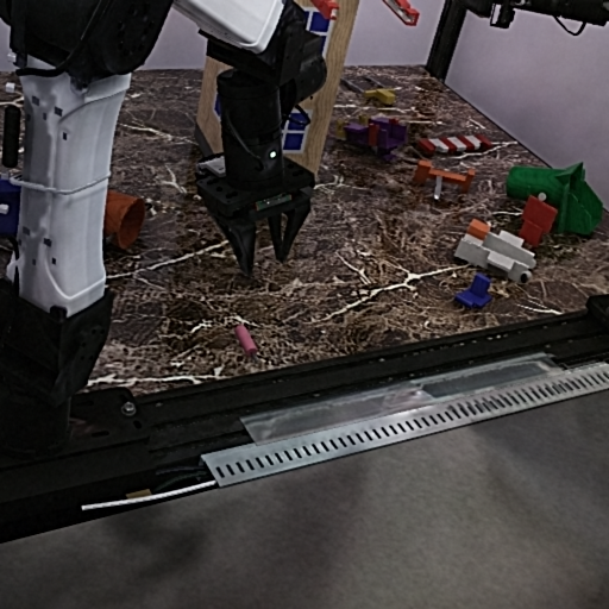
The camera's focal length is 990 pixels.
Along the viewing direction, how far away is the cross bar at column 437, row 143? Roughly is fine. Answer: Approximately 1.5 m.
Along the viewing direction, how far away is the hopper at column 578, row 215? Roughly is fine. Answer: Approximately 1.4 m.
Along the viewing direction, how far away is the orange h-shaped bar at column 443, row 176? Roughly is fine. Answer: Approximately 1.4 m.
